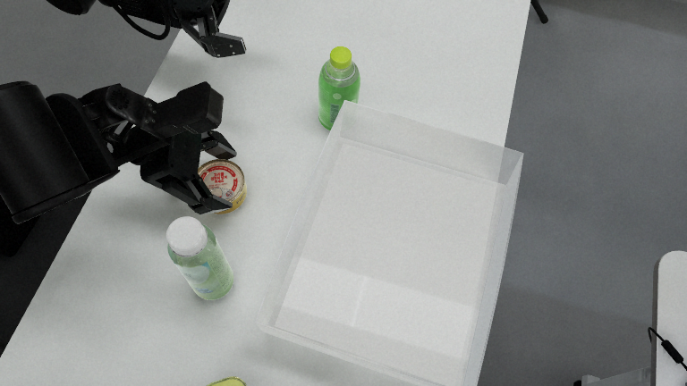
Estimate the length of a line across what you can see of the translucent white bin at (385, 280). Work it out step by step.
Actual span ≈ 34.3 cm
Edge pixels: (361, 366), (435, 127)
Span in pixels = √((435 − 361)² + (366 − 127)²) = 250 px
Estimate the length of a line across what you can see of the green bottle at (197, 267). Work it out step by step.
Actual span ≈ 5.3 cm
Edge pixels: (183, 276), (223, 254)
Span in pixels = √((223 − 183)² + (276 − 254)²) = 46 px
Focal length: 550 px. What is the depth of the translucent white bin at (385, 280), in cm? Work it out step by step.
Distance = focal length × actual span ÷ span in pixels = 550 × 34.3 ÷ 250 = 75.5 cm
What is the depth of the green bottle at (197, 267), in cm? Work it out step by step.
Distance = focal length × actual span ÷ span in pixels = 550 × 5.3 ÷ 46 = 63.4 cm
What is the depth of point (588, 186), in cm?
172.6
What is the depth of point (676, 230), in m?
1.669
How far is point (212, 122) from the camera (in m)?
0.596
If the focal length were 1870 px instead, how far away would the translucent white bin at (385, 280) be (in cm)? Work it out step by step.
Distance = focal length × actual span ÷ span in pixels = 1870 × 34.3 ÷ 250 = 256.6 cm
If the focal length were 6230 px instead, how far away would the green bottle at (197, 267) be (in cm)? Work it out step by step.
Distance = focal length × actual span ÷ span in pixels = 6230 × 5.3 ÷ 46 = 717.8 cm
